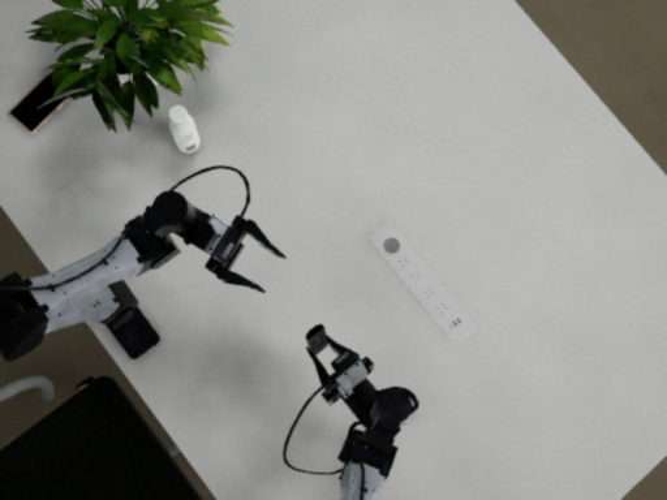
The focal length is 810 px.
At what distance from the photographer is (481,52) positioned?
1790 millimetres

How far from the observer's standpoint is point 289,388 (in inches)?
63.77

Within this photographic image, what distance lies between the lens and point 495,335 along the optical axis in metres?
1.663

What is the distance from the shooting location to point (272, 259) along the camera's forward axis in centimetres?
167.1

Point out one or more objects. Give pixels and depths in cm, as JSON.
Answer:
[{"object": "white socket strip", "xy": [447, 307], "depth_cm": 166.6}, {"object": "white bottle", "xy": [179, 116], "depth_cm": 154.8}, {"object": "black remote control", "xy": [313, 341], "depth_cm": 136.4}, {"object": "green plant", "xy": [129, 57], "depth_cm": 155.1}]

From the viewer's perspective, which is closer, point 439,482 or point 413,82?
point 439,482

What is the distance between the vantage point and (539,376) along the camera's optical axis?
1.650m

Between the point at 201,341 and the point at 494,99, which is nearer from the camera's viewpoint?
the point at 201,341

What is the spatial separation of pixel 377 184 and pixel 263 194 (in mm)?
239

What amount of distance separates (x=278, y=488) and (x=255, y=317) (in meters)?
0.339

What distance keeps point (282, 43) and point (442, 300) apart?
654 mm

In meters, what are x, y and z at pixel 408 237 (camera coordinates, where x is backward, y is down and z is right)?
(-1.695, -0.026, 0.156)

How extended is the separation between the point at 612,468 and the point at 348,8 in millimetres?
1114

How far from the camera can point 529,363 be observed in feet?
5.427

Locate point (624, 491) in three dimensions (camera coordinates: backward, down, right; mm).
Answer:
(-1612, 479, 577)

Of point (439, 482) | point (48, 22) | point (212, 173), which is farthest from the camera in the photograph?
point (212, 173)

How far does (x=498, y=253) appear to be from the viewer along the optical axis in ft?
5.572

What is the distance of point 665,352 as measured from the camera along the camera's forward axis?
1.673 m
